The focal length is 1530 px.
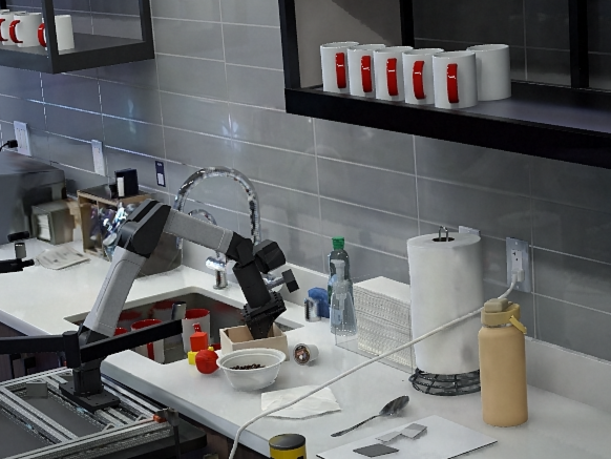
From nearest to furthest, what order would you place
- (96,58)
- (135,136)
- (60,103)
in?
1. (96,58)
2. (135,136)
3. (60,103)

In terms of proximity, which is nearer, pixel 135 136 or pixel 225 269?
pixel 225 269

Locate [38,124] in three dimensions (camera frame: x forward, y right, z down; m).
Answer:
(5.229, -0.913, -0.359)

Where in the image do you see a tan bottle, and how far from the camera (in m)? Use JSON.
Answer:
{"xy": [508, 382], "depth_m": 3.041}

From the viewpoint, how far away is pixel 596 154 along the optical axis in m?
2.534

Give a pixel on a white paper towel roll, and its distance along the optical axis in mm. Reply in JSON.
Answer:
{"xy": [457, 277], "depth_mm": 3221}

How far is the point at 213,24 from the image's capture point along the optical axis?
13.566 ft

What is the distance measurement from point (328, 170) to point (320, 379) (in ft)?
2.014

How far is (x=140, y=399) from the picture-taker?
3.403 m

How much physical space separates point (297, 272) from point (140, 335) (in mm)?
1037

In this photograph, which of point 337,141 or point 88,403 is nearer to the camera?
point 88,403

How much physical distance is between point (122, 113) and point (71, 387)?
1.403 meters

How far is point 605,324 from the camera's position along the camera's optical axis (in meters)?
3.087

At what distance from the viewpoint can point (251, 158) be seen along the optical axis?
4103 millimetres

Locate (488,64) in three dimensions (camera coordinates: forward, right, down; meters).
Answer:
(2.948, 0.351, -0.316)

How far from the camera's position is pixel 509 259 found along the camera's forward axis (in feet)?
10.785

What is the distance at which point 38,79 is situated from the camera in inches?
203.04

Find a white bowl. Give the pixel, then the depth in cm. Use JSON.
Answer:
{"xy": [224, 361], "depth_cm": 344.9}

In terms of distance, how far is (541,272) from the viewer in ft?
10.560

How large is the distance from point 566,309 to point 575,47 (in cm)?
55.5
